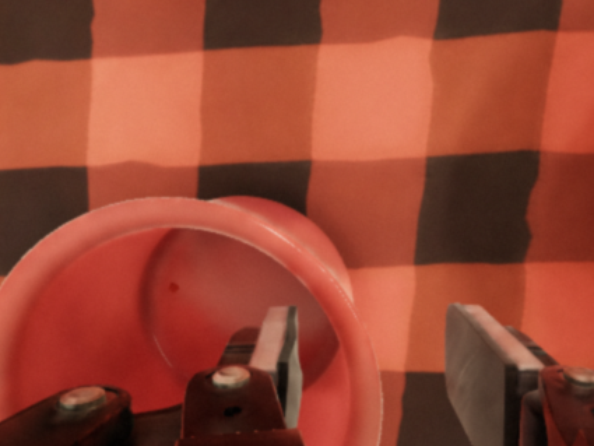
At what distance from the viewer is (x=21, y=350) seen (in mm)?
126

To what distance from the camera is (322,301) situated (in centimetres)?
11.2

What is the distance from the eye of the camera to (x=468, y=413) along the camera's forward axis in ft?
0.320

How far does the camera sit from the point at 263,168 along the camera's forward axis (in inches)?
7.42

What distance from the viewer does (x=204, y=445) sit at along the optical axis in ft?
0.162

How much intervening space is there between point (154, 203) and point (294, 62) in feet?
0.305

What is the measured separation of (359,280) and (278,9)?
10.0cm

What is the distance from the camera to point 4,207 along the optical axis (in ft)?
0.657

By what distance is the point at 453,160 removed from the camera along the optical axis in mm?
181

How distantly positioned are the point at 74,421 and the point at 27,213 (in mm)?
156

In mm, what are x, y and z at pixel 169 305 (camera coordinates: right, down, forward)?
(-47, 30, 196)

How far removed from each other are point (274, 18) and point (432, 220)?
9.0 centimetres

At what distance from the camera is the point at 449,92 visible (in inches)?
7.01

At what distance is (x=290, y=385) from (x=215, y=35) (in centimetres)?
13.8

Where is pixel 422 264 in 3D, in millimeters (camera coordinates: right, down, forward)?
(46, 15, 187)

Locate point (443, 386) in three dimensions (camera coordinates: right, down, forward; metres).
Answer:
(0.055, 0.061, 0.192)

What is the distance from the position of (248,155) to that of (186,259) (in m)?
0.044

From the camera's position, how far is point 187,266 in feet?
0.633
